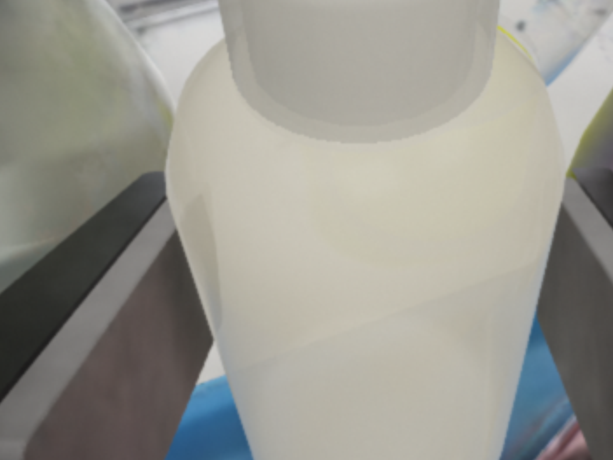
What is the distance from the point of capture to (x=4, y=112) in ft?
0.391

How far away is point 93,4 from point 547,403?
101 millimetres

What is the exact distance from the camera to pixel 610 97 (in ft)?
0.323

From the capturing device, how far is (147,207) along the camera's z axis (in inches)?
3.08

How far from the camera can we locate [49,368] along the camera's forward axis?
0.051 meters

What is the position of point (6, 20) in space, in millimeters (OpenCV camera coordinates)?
(-43, -30, 118)

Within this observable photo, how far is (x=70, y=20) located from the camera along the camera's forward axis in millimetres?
128

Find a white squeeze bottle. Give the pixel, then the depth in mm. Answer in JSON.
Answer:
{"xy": [360, 420], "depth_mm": 74}

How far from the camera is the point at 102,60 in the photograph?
131mm

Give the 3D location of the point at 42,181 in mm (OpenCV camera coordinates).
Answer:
(-40, -7, 125)

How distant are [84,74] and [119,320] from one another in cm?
7.8

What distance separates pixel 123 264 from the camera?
6.6 cm

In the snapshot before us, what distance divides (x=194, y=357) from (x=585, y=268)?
0.039 metres

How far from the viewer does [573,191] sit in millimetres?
79
